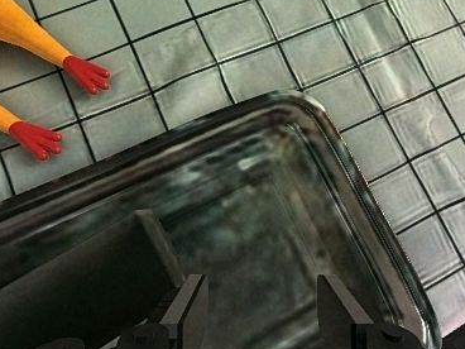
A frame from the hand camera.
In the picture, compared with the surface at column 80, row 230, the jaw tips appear lower.
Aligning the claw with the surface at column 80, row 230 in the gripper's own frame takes 10.6 cm to the left and 1.6 cm up.
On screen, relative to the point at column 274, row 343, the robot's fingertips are higher.
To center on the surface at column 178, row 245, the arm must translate left.
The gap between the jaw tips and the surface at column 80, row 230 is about 11.9 cm.
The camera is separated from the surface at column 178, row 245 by 16.2 cm.
